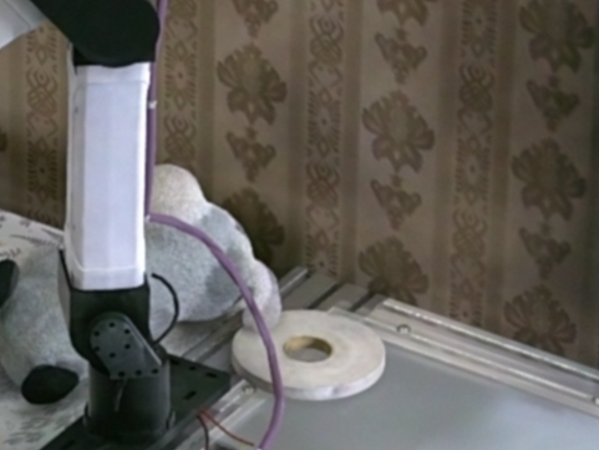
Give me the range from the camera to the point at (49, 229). Around 3.88 m.
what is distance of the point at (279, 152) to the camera 3.80 m or so.
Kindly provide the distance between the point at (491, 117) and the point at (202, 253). Close to 0.26 m.
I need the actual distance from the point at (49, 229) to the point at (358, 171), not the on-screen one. About 0.29 m, straight-line.
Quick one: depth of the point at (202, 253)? Approximately 3.69 m.
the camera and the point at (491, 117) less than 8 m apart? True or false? True.
